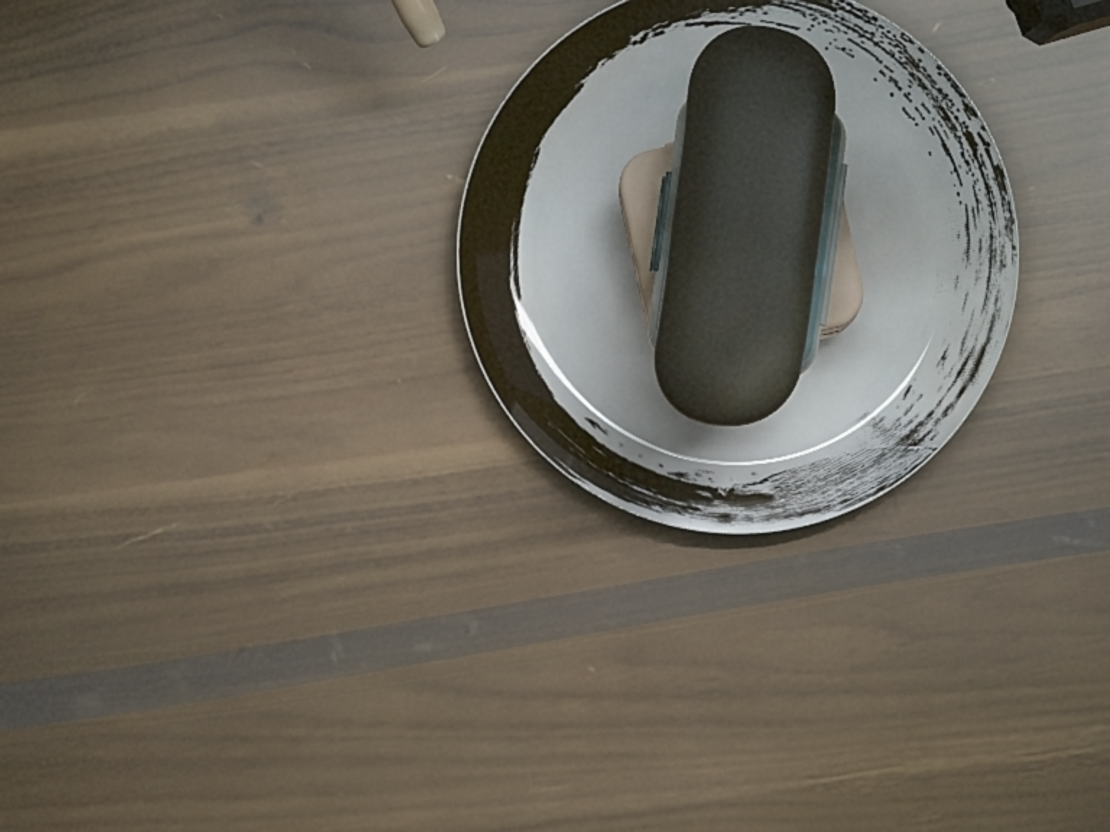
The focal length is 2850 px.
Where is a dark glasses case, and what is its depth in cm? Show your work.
Location: (760, 317)
Edge pixels: (720, 425), (771, 27)
Apparent size = √((771 − 720)² + (425 − 27)²) = 401 px
Real size ≈ 17.0 cm
Distance from the camera = focal length × real size ÷ apparent size = 2850 × 17.0 ÷ 401 = 120.8 cm
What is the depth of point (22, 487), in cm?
132.9
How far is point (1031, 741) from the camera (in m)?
1.308
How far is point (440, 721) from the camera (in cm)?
131.6
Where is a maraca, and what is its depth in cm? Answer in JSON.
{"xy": [414, 10], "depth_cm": 125.4}
